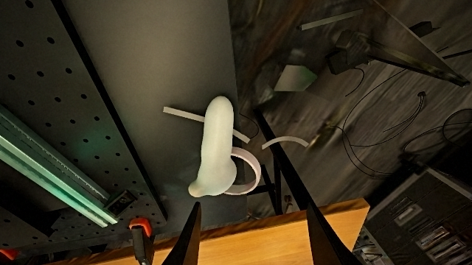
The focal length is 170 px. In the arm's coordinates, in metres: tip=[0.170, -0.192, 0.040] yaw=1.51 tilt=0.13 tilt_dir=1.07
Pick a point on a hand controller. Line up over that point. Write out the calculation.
Hand controller: pixel (214, 168)
Going straight down, the gripper lands at: (236, 132)
Error right in the image ≈ -0.029 m
Error up in the image ≈ -0.037 m
Image right, in the arm's axes = (cos(yaw), sin(yaw)) = (cos(1.51), sin(1.51)) = (0.061, 0.998)
Image up, in the arm's axes = (-sin(yaw), cos(yaw)) = (-0.998, 0.061)
Move = error right × image right + error up × image up = -0.029 × (0.061, 0.998) + (-0.037) × (-0.998, 0.061) = (0.035, -0.031) m
New position = tip + move = (0.170, -0.192) + (0.035, -0.031) = (0.205, -0.223) m
Distance to move = √(0.035² + (-0.031)²) = 0.047 m
Lined up to begin with (within 0.02 m)? 0.047 ≥ 0.02, so no
